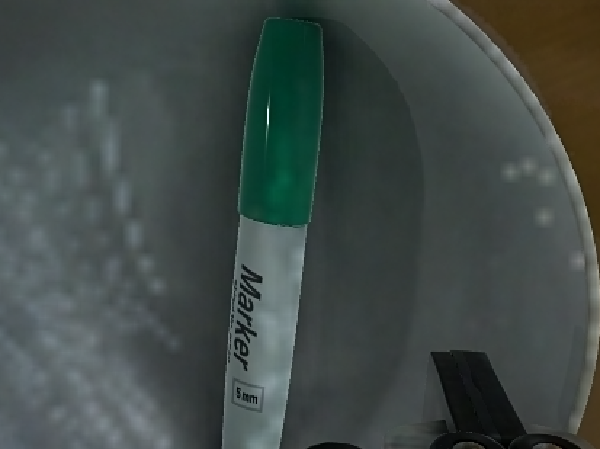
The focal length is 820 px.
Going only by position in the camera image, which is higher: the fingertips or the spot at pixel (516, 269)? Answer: The spot at pixel (516, 269)
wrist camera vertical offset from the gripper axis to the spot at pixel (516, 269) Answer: Up 11 millimeters
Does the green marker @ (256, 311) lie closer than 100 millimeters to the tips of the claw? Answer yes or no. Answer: Yes
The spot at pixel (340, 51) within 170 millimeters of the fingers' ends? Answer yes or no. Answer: Yes
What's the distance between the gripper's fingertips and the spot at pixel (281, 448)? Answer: About 105 millimeters
